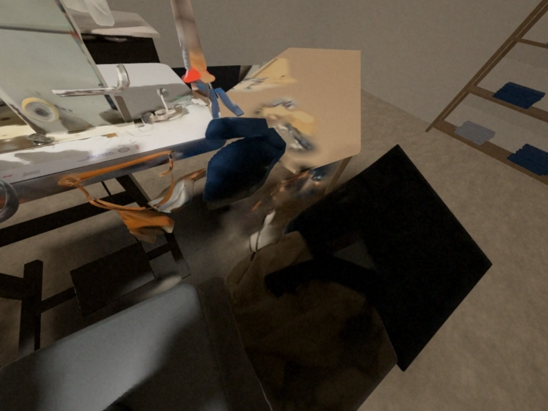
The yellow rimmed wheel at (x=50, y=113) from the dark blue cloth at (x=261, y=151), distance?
0.396 metres.
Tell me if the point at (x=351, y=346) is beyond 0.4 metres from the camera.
Yep.
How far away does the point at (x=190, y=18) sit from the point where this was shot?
0.348 metres.
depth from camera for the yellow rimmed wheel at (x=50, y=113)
0.286 metres.
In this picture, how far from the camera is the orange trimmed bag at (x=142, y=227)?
0.416 metres.
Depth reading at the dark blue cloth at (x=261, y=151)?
0.469 metres.
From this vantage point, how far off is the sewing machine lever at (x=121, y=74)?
0.321 metres.
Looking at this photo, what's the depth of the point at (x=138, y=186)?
0.695 metres.
